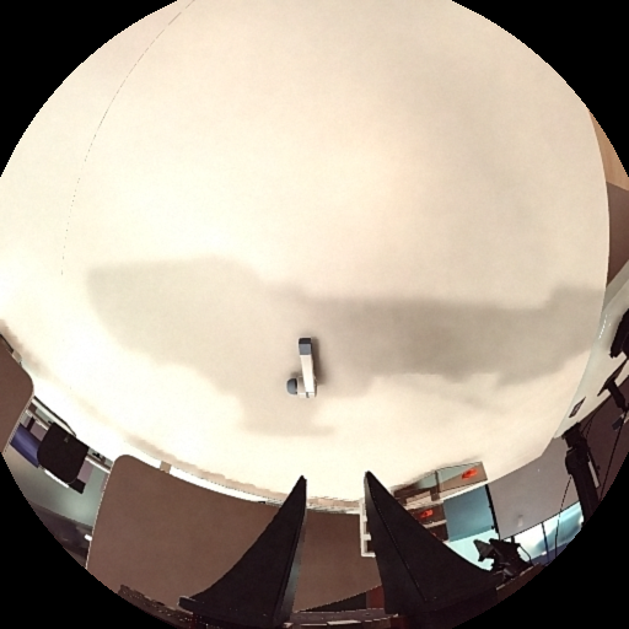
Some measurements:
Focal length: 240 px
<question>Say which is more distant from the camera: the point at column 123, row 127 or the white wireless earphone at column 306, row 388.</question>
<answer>the white wireless earphone at column 306, row 388</answer>
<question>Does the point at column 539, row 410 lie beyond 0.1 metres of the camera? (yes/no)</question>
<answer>yes</answer>
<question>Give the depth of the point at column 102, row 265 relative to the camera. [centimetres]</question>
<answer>about 9.3 centimetres</answer>
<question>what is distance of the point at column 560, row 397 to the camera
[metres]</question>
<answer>about 0.195 metres</answer>
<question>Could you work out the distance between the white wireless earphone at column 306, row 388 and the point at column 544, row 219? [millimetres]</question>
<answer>about 161 millimetres</answer>
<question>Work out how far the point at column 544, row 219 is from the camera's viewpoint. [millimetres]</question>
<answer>about 72 millimetres</answer>
